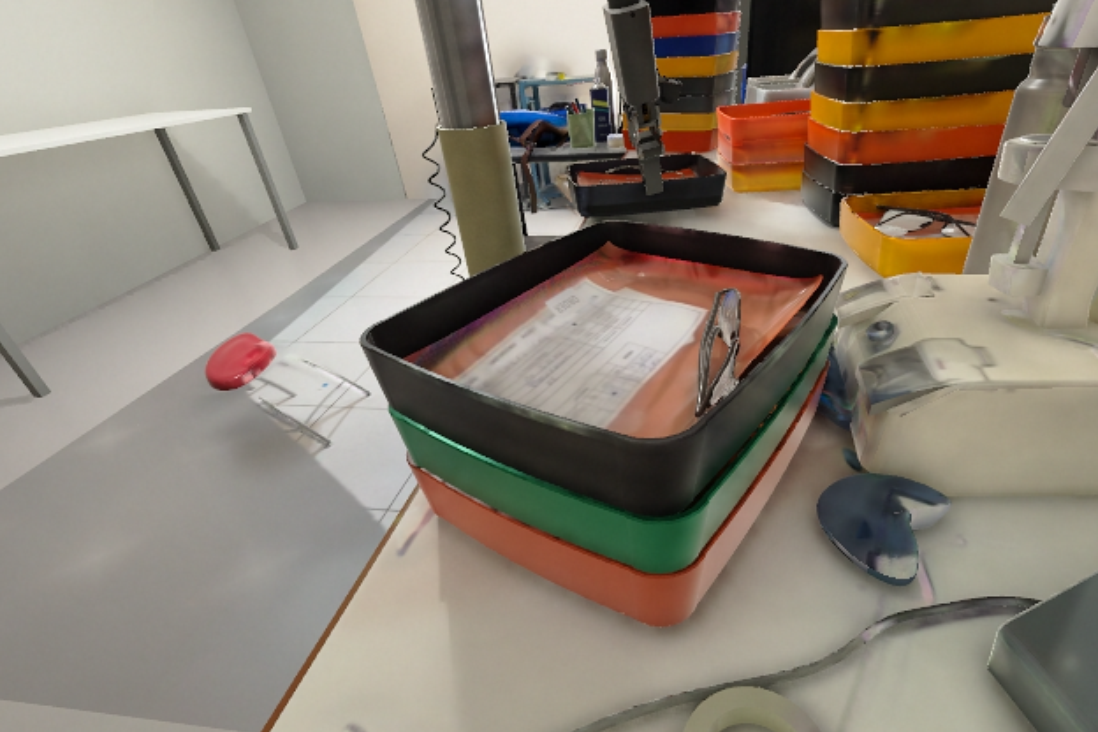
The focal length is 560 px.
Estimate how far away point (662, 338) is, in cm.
32.7
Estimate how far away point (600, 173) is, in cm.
92.3
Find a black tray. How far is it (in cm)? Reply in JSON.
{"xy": [708, 187], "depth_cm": 79.0}
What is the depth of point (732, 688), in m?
0.22
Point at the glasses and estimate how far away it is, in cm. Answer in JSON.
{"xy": [731, 307], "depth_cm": 31.0}
